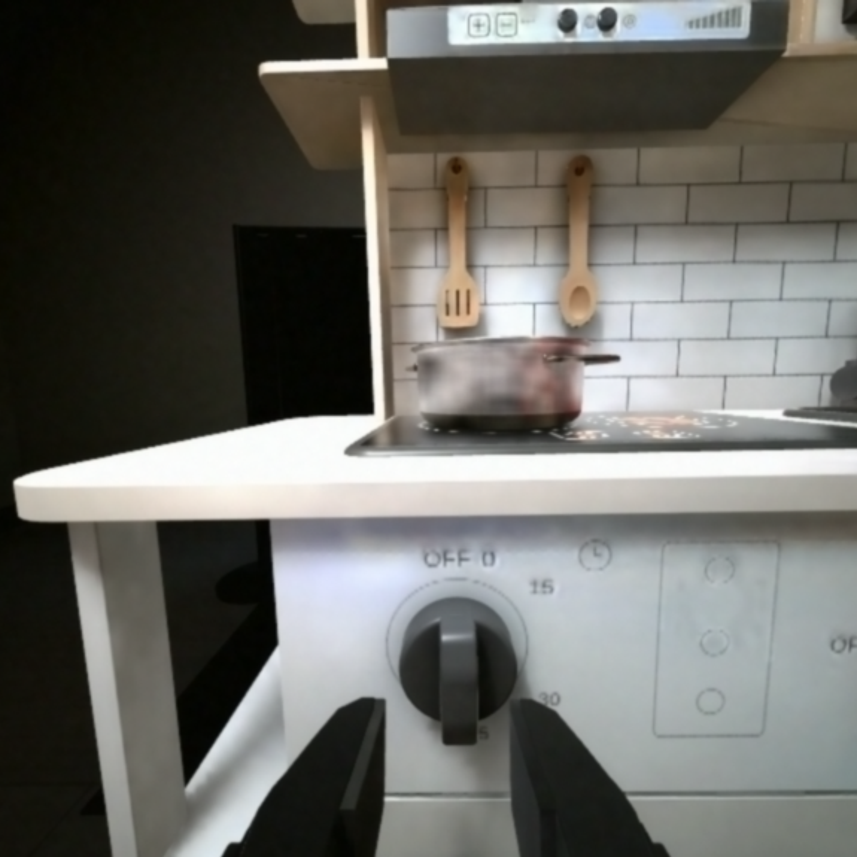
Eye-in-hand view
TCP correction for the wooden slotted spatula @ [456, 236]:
1.3 cm right and 29.1 cm up
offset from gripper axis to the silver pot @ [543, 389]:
5.6 cm right and 11.6 cm up
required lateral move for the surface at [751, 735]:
Right
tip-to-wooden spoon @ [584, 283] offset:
13.4 cm right, 24.7 cm up and 23.0 cm forward
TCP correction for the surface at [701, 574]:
9.2 cm right and 3.3 cm up
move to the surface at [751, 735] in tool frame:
11.6 cm right, 2.9 cm down and 4.9 cm forward
